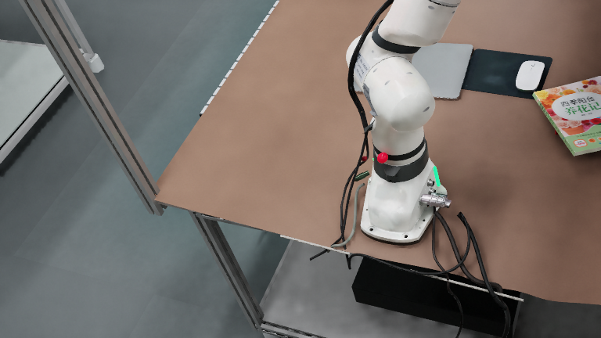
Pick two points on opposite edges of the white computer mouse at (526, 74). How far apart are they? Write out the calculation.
True span ≈ 6.1 cm
Endpoints: (518, 72), (540, 79)
Span in the image = √((540 − 518)² + (79 − 72)²) = 23 px
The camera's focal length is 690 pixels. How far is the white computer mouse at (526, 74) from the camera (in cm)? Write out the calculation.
Distance = focal length × true span / span in the image = 690 × 6.1 / 23 = 183.0 cm
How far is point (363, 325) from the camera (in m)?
2.108
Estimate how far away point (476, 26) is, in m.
1.959
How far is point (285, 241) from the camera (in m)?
2.540
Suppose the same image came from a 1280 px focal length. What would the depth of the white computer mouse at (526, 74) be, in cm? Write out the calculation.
Distance = focal length × true span / span in the image = 1280 × 6.1 / 23 = 339.5 cm
